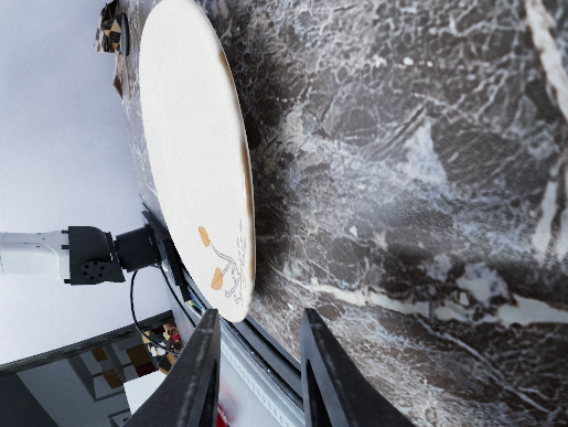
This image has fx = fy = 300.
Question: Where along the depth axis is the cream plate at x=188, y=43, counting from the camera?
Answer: The depth is 13.3 cm.

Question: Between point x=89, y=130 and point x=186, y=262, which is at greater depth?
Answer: It would be point x=89, y=130.

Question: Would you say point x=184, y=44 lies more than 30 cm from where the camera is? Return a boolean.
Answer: False

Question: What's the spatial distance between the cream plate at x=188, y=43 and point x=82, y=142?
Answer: I'd say 50.7 cm.

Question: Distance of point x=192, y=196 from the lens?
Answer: Looks like 21.4 cm.

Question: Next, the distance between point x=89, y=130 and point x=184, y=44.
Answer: My estimate is 49.7 cm.

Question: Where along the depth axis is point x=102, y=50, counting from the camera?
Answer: The depth is 33.4 cm.

